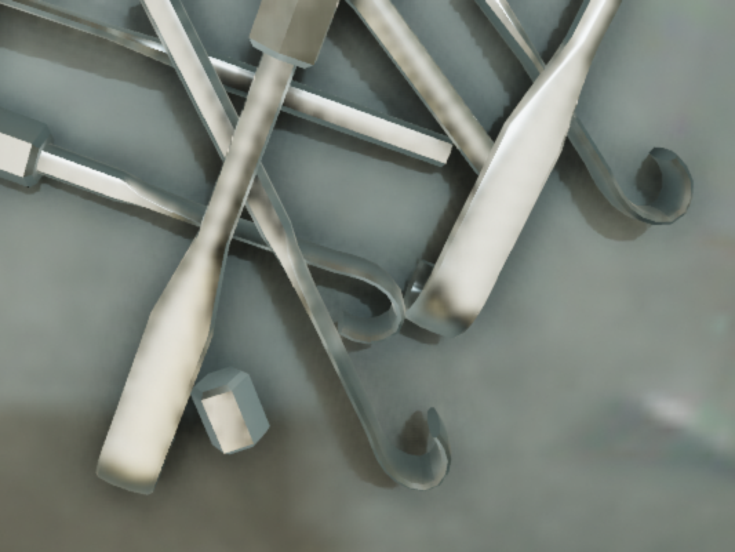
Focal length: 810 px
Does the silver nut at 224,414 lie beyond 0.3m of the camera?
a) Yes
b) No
b
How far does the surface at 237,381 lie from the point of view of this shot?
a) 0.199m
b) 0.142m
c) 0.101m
b
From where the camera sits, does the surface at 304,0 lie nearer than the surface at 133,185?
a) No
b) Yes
b
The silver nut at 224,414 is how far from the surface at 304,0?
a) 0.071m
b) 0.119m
a
